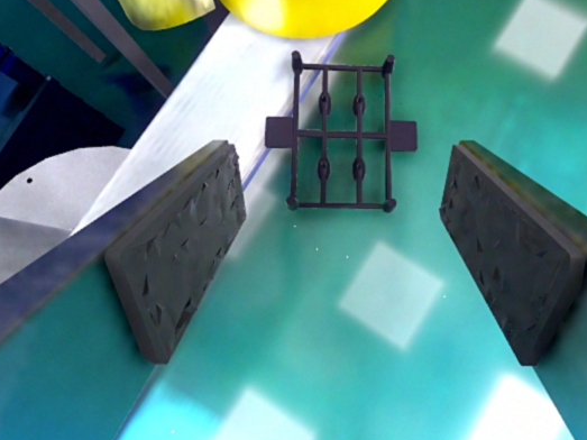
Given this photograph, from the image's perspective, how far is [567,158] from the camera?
0.121m

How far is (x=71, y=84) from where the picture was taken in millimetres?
1076

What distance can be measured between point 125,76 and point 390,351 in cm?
117.2

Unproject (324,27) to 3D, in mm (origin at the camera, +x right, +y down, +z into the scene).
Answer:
(15, -82, 139)

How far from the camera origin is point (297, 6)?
0.129 meters

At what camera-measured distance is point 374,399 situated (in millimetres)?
116

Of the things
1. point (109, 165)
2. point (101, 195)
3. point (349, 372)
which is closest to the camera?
point (349, 372)

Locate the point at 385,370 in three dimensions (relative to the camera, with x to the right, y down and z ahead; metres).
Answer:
(0.036, 0.058, 0.117)

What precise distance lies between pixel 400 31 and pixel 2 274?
481 mm

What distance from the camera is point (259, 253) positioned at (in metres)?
0.134

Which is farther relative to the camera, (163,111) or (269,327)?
(163,111)

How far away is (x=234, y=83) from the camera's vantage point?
14.7 centimetres

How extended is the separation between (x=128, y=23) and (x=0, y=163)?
0.588 metres

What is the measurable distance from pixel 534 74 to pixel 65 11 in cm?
139.7

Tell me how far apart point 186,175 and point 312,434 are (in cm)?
10.6

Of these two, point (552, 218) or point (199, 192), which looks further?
point (199, 192)

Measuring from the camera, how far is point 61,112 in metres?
0.848

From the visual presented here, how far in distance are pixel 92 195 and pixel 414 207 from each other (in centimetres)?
69.4

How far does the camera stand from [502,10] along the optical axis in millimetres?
139

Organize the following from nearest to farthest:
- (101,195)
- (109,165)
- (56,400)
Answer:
(56,400)
(101,195)
(109,165)

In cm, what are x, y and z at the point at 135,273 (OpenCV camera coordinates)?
(-2.1, 0.7, 4.8)

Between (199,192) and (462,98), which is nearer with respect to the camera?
(199,192)

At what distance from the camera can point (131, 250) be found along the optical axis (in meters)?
0.047
